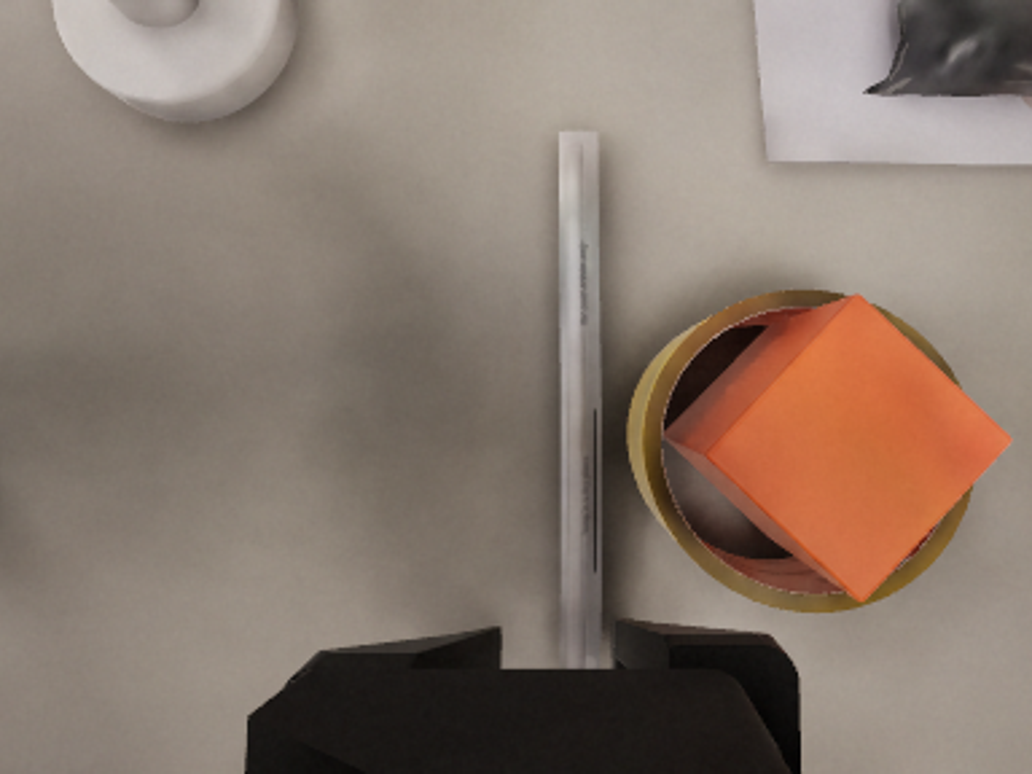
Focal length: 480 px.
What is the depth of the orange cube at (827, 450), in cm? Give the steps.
Physical size: about 5.8 cm
Endpoints: (755, 526), (920, 352)
Apparent size = sqrt((920 - 755)^2 + (526 - 352)^2) = 240 px
Depth = focal length * physical size / apparent size = 480 * 5.8 / 240 = 11.6 cm
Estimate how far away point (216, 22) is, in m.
0.149
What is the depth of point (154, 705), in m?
0.155
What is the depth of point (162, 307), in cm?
15.9
